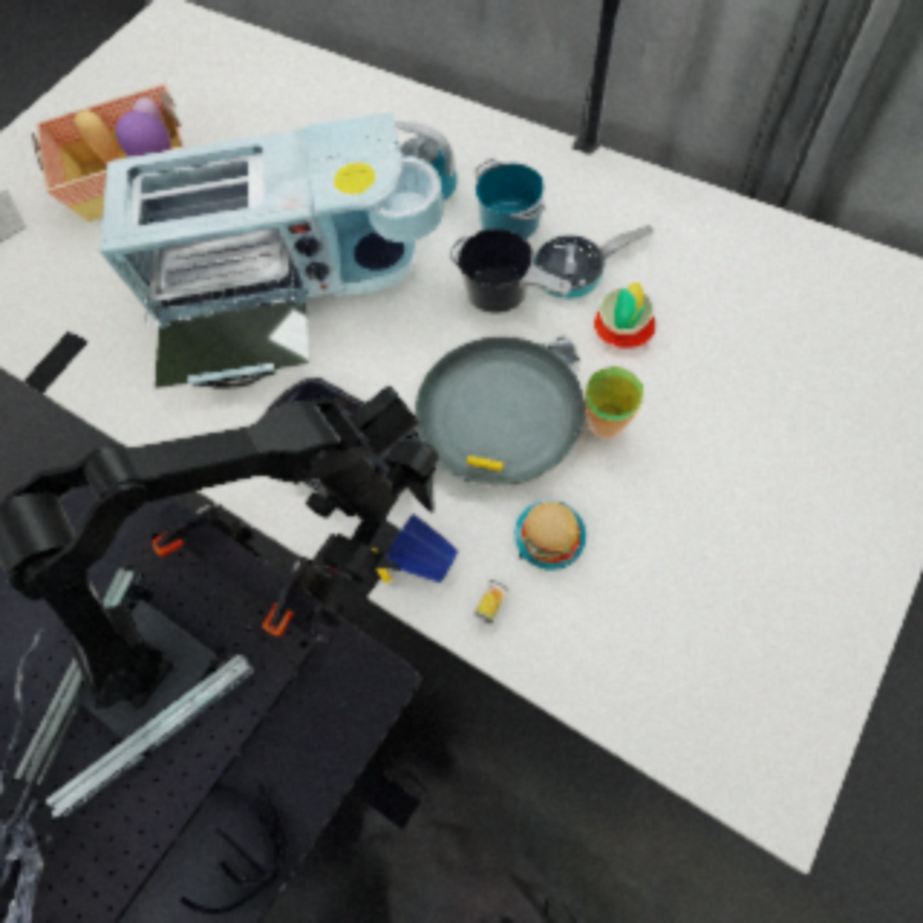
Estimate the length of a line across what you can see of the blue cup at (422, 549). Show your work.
True size ≈ 7.8 cm
Edges: (398, 536), (449, 565)
Size in the image = √((449 - 398)² + (565 - 536)²) = 59 px
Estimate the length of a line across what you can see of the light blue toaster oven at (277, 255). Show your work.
True size ≈ 49.4 cm
Edges: (124, 283), (438, 226)
Size in the image = √((438 - 124)² + (283 - 226)²) = 319 px
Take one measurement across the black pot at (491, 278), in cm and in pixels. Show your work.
True size ≈ 12.8 cm
Edges: (498, 228), (519, 305)
Size in the image = √((519 - 498)² + (305 - 228)²) = 80 px
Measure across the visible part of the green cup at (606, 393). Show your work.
True size ≈ 7.9 cm
Edges: (586, 393), (643, 393)
Size in the image = 643 - 586 = 57 px
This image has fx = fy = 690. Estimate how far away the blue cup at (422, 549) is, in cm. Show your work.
Depth = focal length × true size / size in the image = 690 × 7.8 / 59 = 91.2 cm
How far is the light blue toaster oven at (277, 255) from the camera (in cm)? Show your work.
Depth = focal length × true size / size in the image = 690 × 49.4 / 319 = 106.9 cm
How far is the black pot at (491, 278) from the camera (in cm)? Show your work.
Depth = focal length × true size / size in the image = 690 × 12.8 / 80 = 110.4 cm
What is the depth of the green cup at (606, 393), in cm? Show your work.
Depth = focal length × true size / size in the image = 690 × 7.9 / 57 = 95.6 cm
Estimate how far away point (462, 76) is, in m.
1.907
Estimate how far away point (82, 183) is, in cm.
121.1
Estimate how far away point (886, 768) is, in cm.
145.3
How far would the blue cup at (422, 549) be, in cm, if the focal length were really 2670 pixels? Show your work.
Depth = focal length × true size / size in the image = 2670 × 7.8 / 59 = 353.0 cm
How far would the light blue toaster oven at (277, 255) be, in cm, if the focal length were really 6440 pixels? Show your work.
Depth = focal length × true size / size in the image = 6440 × 49.4 / 319 = 997.3 cm
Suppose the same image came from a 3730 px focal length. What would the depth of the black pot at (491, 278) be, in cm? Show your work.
Depth = focal length × true size / size in the image = 3730 × 12.8 / 80 = 596.8 cm
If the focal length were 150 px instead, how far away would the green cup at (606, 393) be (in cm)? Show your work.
Depth = focal length × true size / size in the image = 150 × 7.9 / 57 = 20.8 cm
